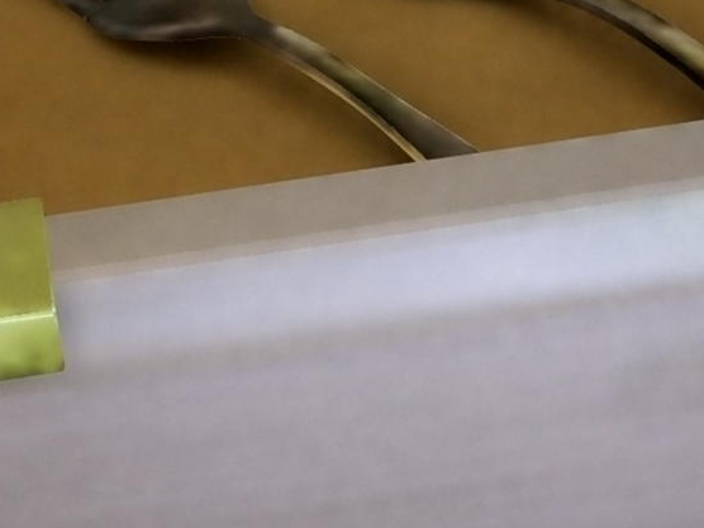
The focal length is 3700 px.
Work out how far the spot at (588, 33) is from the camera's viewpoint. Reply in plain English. From where the picture was taken, the spot at (588, 33) is about 638 millimetres away.
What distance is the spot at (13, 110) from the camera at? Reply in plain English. The camera's distance to the spot at (13, 110) comes out to 633 millimetres.
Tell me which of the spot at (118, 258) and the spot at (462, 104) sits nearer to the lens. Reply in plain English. Between the spot at (462, 104) and the spot at (118, 258), the nearer to the camera turns out to be the spot at (118, 258).
